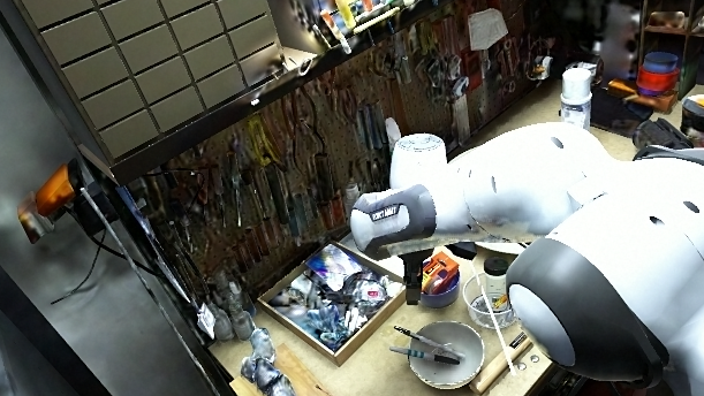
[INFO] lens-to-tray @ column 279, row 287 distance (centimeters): 125.7
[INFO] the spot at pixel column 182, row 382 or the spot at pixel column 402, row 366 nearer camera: spot at pixel column 402, row 366
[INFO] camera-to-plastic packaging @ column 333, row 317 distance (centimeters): 107.3
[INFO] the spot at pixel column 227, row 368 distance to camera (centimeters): 112.8
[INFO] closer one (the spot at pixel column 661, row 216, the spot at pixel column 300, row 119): spot at pixel column 661, row 216
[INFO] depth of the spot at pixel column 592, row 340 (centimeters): 34.5
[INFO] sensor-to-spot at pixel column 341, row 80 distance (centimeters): 122.7
